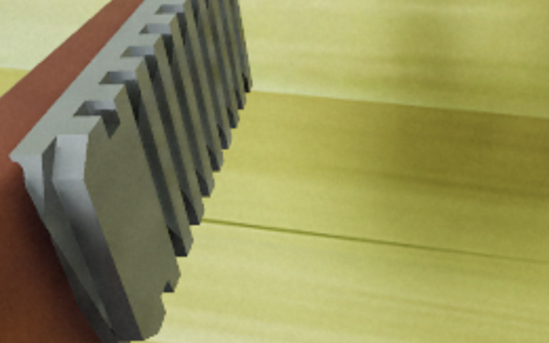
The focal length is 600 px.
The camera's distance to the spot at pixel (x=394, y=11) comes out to 168 mm.
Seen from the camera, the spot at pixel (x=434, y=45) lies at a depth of 169 mm.
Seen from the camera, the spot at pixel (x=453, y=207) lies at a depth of 192 mm.
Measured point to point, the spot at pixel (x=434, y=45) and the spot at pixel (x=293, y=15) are 44 mm apart.
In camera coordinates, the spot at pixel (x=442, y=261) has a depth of 202 mm.
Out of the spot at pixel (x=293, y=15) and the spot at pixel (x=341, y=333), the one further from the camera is the spot at pixel (x=341, y=333).
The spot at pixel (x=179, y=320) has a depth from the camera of 251 mm.
